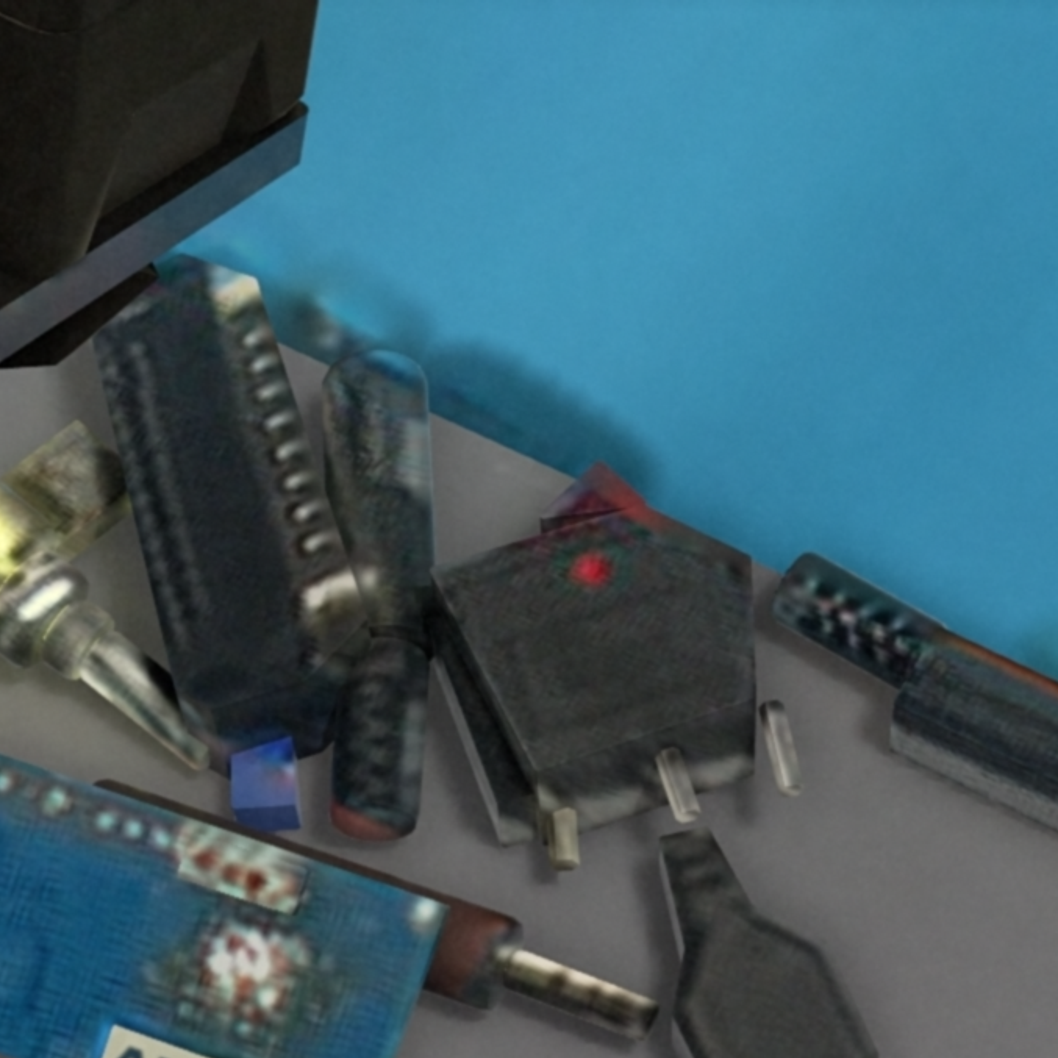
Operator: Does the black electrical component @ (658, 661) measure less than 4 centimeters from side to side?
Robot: Yes.
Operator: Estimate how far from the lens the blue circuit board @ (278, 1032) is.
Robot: 28.3 centimeters.
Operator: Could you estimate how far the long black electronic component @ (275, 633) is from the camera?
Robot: 29.4 centimeters.
